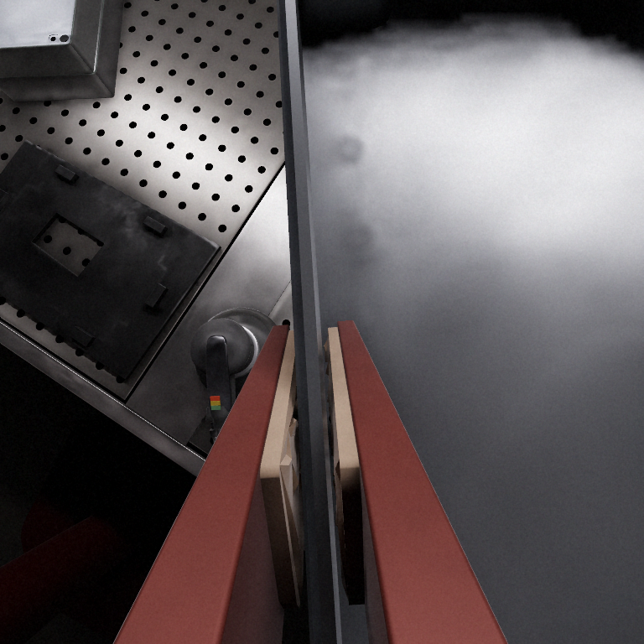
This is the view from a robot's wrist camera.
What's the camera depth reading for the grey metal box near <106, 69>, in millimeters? Depth: 491 mm.
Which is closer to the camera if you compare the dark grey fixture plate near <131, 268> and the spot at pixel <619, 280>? The nearer one is the spot at pixel <619, 280>.
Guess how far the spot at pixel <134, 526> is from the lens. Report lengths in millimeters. Somewhere near 824 mm.
